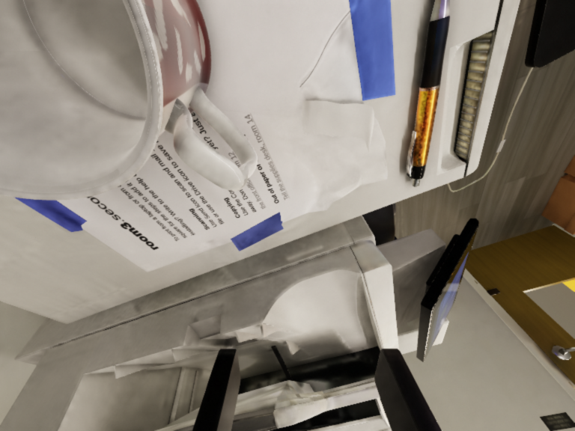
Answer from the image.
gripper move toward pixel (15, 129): 12 centimetres left, then 9 centimetres up, then 2 centimetres forward
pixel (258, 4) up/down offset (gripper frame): 16 centimetres up
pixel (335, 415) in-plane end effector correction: 8 centimetres right, then 40 centimetres down
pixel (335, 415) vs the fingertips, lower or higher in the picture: lower
